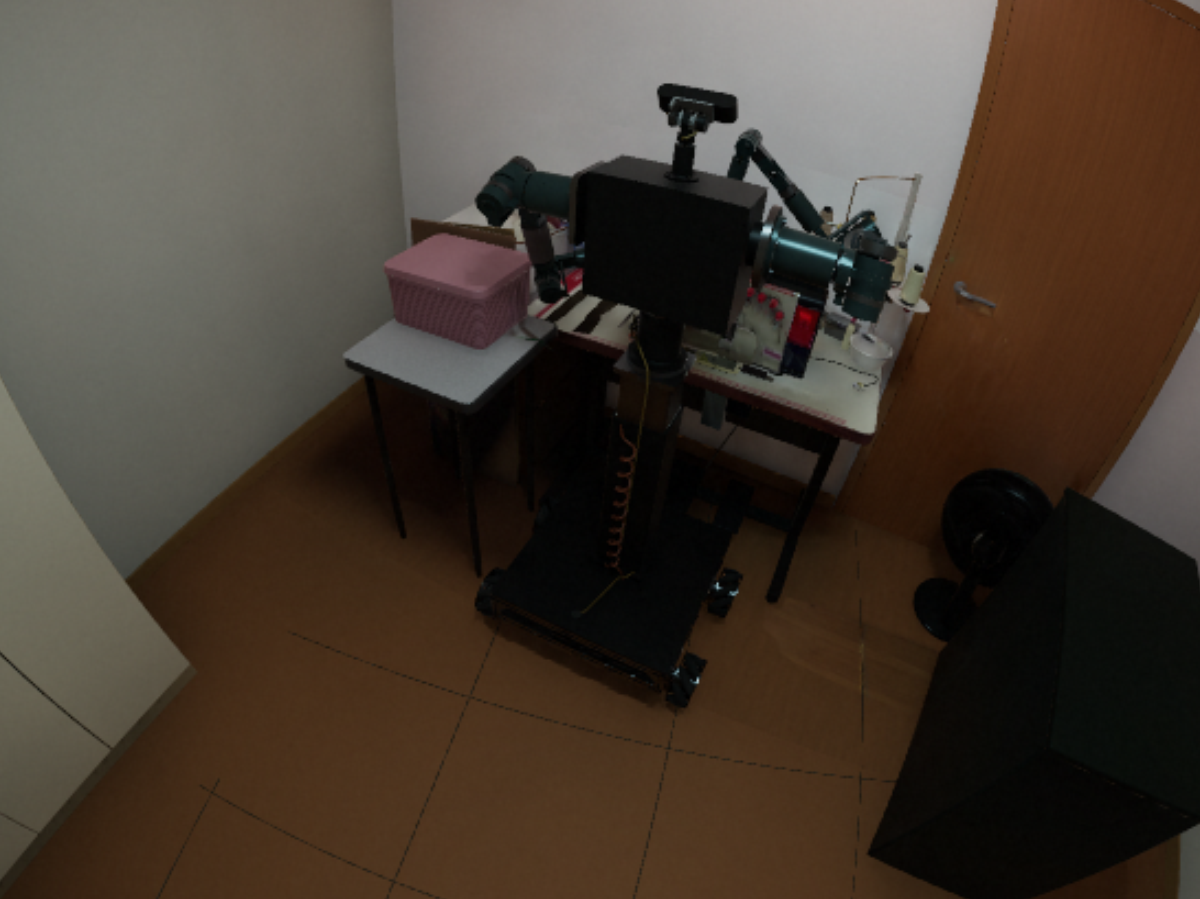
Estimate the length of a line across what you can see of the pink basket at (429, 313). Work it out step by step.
Real span ≈ 39.2 cm
Opposite edges: (393, 314), (527, 307)
Apparent span = √((527 - 393)² + (314 - 307)²) = 134 px
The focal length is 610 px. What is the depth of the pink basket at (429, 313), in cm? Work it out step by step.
Distance from the camera = focal length · real span / apparent span = 610 · 39.2 / 134 = 178.4 cm
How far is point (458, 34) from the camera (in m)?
1.93
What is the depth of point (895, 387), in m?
1.90
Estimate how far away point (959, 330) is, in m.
1.67
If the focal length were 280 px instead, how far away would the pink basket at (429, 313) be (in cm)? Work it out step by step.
Distance from the camera = focal length · real span / apparent span = 280 · 39.2 / 134 = 81.9 cm
